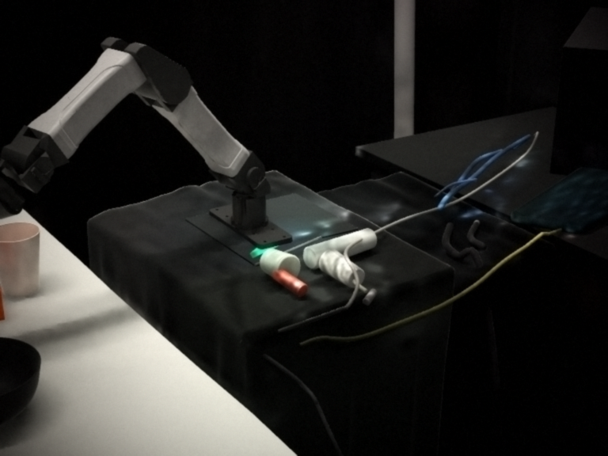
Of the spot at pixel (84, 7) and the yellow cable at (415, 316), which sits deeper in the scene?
the spot at pixel (84, 7)
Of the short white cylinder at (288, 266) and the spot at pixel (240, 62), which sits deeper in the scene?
the spot at pixel (240, 62)
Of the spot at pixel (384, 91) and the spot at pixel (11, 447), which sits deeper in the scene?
the spot at pixel (384, 91)
